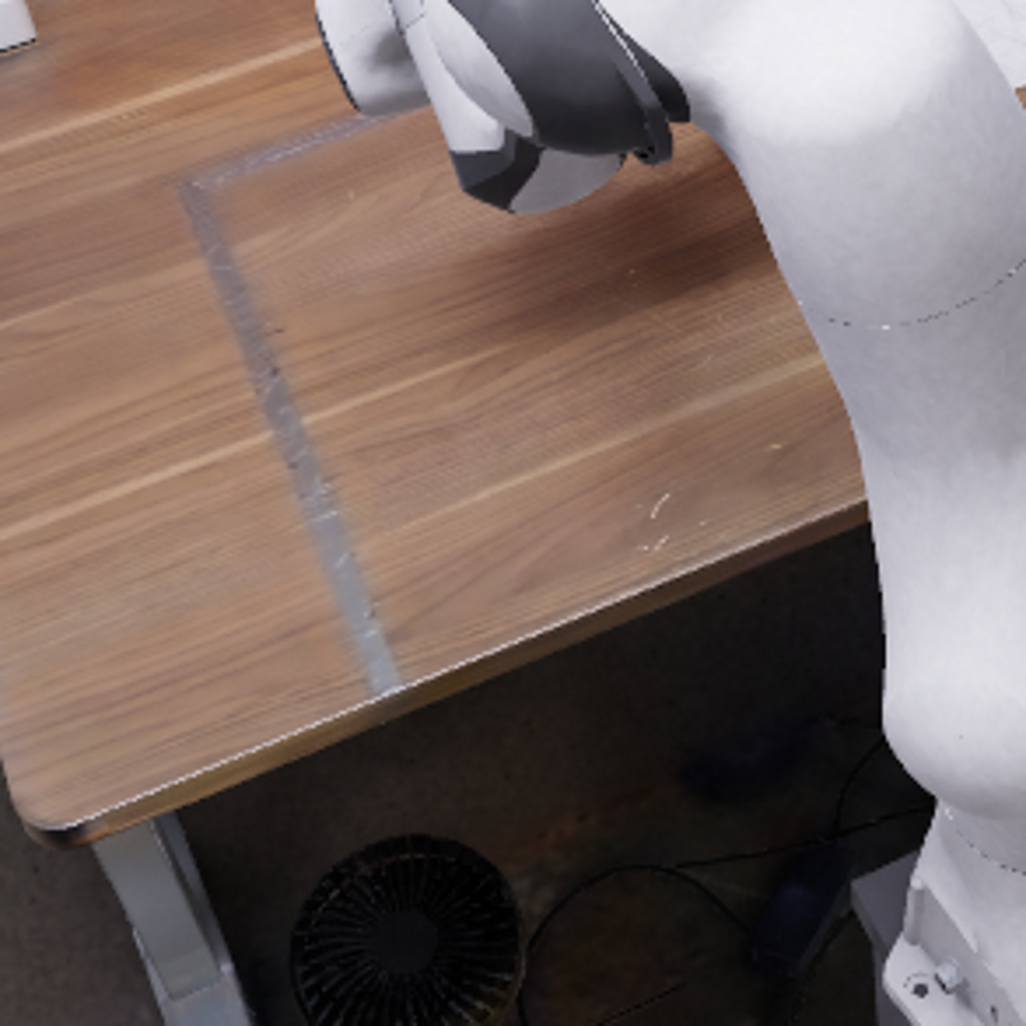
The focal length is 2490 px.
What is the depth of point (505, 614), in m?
1.485
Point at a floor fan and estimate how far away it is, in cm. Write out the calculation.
Location: (397, 950)
Edges: (294, 929), (524, 929)
Apparent size = 524 − 294 = 230 px
True size ≈ 20.4 cm
Depth = focal length × true size / apparent size = 2490 × 20.4 / 230 = 220.9 cm
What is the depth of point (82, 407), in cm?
161.5
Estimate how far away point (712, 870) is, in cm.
231.6
